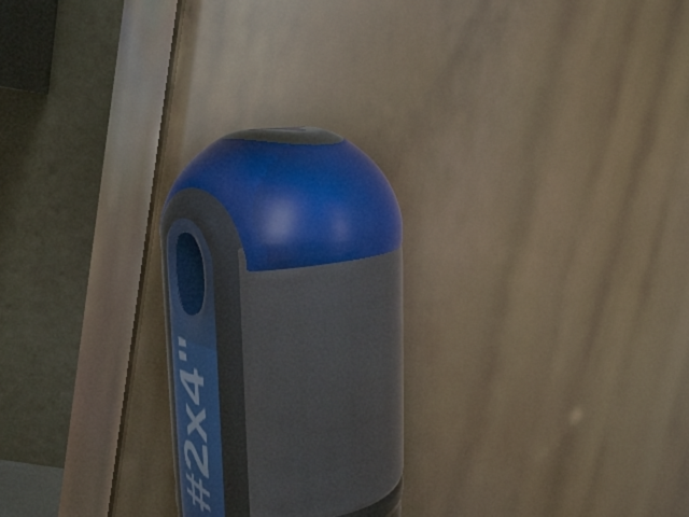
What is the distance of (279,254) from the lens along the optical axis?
0.11 m

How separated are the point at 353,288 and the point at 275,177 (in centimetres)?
1.7

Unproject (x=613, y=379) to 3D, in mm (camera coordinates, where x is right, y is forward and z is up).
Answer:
(45, 152, -20)

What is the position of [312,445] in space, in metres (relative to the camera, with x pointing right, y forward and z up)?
(-0.004, 0.115, -0.024)

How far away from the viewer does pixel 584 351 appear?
151 millimetres

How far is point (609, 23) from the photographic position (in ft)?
0.47

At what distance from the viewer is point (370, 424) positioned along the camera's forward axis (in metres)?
0.12

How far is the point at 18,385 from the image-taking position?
1021 millimetres

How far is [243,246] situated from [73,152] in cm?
93.3

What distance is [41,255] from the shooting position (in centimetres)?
100.2

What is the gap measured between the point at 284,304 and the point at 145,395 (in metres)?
0.05

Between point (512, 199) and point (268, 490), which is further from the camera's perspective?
point (512, 199)

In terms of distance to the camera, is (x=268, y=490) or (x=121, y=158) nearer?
(x=268, y=490)

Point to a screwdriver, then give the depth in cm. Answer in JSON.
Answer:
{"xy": [305, 375], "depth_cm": 11.3}

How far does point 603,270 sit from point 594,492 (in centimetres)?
3.8

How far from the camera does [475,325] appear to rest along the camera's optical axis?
14.9 cm

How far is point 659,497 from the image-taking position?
0.15 m
